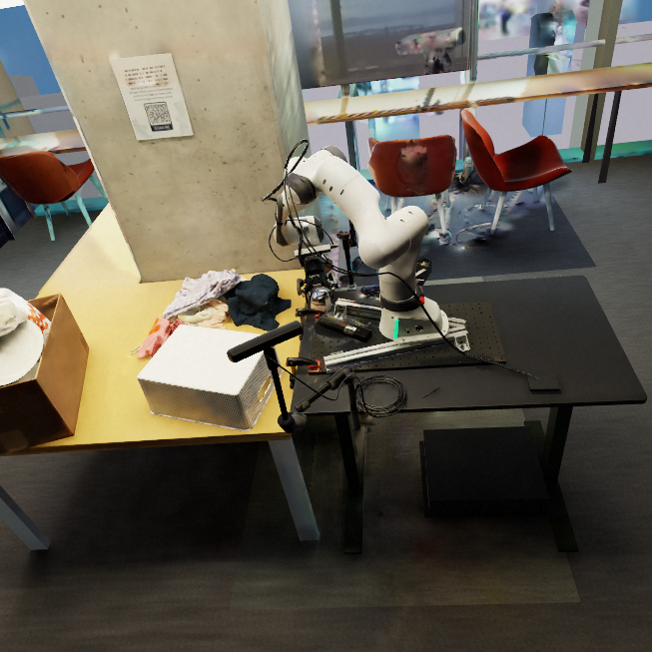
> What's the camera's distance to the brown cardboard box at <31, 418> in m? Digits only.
1.69
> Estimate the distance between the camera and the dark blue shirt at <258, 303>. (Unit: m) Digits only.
2.06
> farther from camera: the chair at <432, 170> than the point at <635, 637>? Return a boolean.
true
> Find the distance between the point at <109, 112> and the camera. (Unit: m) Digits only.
1.98
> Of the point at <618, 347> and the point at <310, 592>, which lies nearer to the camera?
point at <618, 347>
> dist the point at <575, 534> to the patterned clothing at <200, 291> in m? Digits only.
1.73
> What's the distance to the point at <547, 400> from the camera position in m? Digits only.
1.49
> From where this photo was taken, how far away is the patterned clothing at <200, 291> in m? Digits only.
2.16
